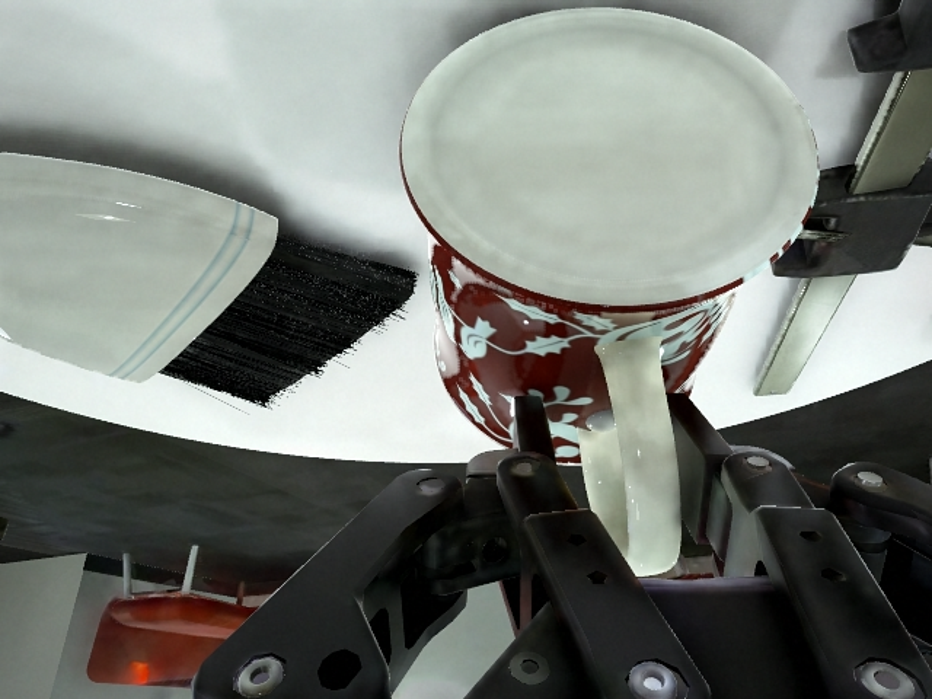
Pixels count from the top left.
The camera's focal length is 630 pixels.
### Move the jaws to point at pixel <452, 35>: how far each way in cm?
Depth aside, aligning with pixel <452, 35> needs a move of 3.9 cm left and 10.0 cm up.

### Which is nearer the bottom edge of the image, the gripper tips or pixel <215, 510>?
Pixel <215, 510> is nearer the bottom of the image than the gripper tips.

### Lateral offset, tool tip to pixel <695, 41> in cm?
I need to move sideways to line up with pixel <695, 41>, and the move is 2.1 cm right.

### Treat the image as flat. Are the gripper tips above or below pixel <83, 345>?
The gripper tips appear below pixel <83, 345> in the image.

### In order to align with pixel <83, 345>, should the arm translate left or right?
In this image, pixel <83, 345> sits on the gripper's left.

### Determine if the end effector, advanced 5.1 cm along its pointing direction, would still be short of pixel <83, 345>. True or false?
true

